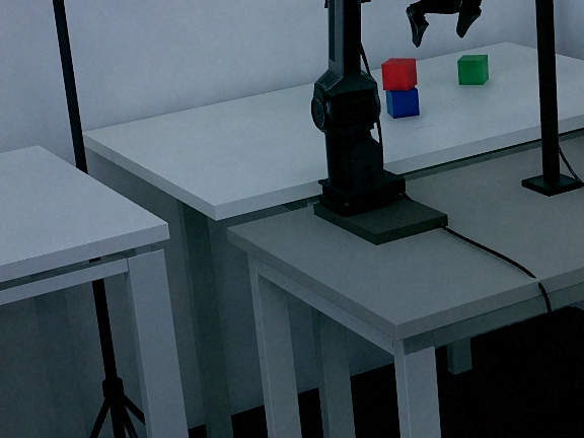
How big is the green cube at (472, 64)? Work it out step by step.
Physical size ≈ 6.2 cm
Edge pixels: (472, 54), (472, 84)
Apparent size = 84 − 54 = 30 px
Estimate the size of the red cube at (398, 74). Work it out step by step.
Physical size ≈ 6.6 cm
Edge pixels: (382, 74), (416, 74)
Apparent size = 416 − 382 = 34 px
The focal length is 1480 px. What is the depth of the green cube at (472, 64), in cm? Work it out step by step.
Depth = focal length × physical size / apparent size = 1480 × 6.2 / 30 = 305.9 cm
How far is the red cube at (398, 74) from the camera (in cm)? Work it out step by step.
Depth = focal length × physical size / apparent size = 1480 × 6.6 / 34 = 287.3 cm
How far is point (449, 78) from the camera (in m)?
3.010
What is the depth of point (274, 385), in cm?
240.7
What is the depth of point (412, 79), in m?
2.747
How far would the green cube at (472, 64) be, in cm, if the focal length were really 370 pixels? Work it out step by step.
Depth = focal length × physical size / apparent size = 370 × 6.2 / 30 = 76.5 cm
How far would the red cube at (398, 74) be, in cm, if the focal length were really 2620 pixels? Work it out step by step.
Depth = focal length × physical size / apparent size = 2620 × 6.6 / 34 = 508.6 cm
